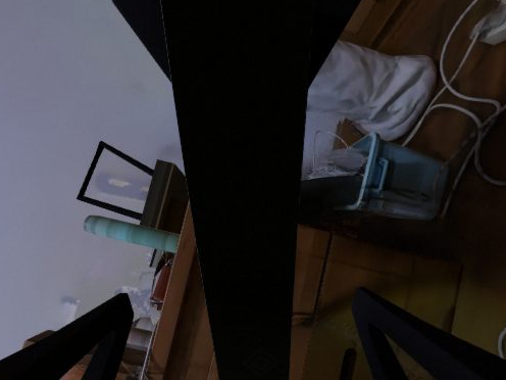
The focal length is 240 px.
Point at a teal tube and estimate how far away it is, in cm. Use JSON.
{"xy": [138, 232], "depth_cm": 38.9}
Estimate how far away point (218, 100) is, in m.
0.08
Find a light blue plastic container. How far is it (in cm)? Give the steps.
Location: (413, 177)
Endpoints: (370, 211), (380, 138)
Apparent span = sqrt((380 - 370)^2 + (211 - 138)^2) = 74 px
True span ≈ 13.7 cm
Depth = focal length * true span / apparent span = 240 * 13.7 / 74 = 44.4 cm
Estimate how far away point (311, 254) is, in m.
0.39
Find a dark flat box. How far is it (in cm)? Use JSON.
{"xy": [155, 210], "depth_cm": 48.8}
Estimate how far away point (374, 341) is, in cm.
9.6
